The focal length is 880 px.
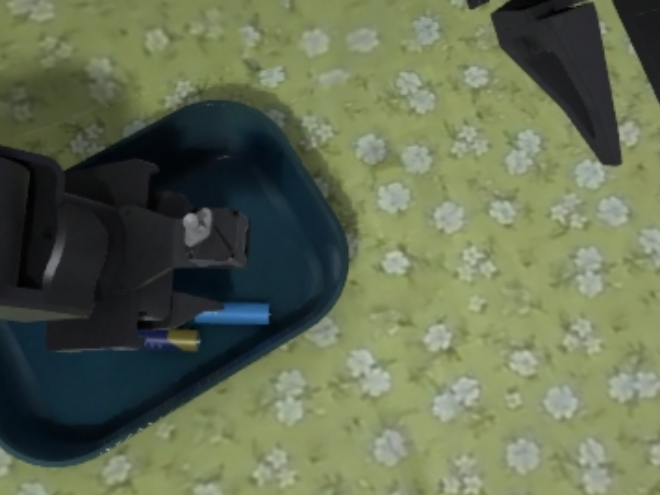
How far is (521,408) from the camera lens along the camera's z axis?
1.931 feet

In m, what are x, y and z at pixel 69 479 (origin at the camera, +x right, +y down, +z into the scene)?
(-0.166, 0.148, 0.574)

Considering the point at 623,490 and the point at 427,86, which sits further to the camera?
the point at 427,86

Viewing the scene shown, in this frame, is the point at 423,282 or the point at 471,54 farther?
the point at 471,54

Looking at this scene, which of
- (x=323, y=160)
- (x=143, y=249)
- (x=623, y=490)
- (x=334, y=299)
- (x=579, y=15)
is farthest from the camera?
(x=323, y=160)

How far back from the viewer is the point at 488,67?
644 millimetres

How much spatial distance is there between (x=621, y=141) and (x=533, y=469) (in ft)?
0.80

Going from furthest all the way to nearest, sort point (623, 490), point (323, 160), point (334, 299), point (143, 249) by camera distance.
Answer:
point (323, 160) → point (623, 490) → point (334, 299) → point (143, 249)

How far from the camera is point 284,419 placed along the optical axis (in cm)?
58.4

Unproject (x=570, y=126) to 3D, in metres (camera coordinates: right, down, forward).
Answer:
(0.175, -0.088, 0.632)

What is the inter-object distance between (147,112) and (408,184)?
19.5 cm

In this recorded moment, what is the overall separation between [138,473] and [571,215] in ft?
1.12

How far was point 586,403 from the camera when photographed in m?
0.59

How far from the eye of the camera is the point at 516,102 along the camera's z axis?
0.64 meters

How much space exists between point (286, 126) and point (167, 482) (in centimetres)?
25.6

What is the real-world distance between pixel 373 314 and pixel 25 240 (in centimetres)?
24.7

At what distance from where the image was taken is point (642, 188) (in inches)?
24.49

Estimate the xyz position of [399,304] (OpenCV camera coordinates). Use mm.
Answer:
(48, 39, 603)

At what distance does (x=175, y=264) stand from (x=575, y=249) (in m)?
0.30

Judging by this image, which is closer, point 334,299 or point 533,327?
point 334,299

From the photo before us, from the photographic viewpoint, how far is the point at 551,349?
0.60 m

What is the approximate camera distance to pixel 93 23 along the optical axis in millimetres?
650

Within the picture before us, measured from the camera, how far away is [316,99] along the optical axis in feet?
2.09
